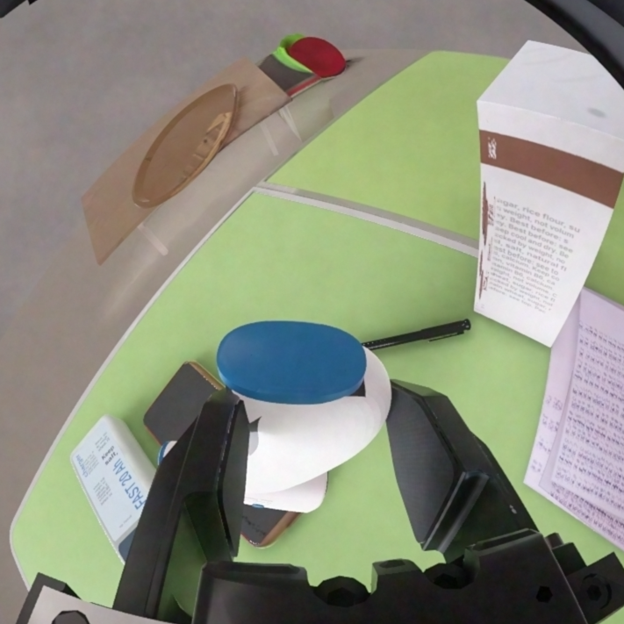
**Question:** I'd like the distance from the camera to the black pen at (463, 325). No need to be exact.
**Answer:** 23 cm.

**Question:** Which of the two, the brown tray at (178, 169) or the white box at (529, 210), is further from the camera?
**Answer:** The brown tray.

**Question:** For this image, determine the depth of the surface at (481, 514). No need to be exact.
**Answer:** 5 cm.

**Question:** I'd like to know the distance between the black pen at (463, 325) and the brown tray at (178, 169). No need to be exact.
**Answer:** 152 cm.

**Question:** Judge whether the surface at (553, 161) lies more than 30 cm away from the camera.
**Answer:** No.

